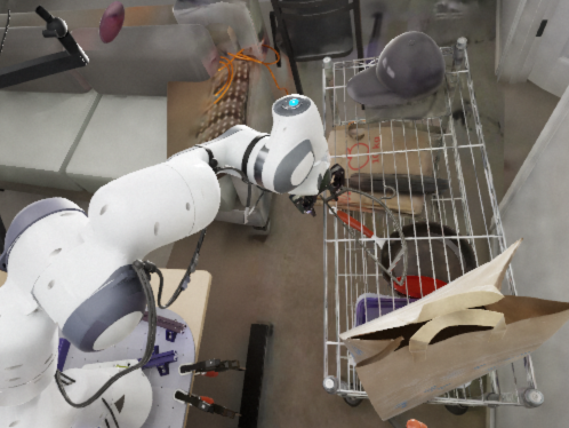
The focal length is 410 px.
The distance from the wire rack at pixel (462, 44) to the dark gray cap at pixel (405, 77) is 0.25 m.
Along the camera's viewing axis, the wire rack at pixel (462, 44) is 1.15 m out.
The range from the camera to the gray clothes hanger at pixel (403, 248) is 0.96 m.
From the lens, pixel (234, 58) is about 1.89 m away.
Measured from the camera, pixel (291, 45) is 2.07 m away.
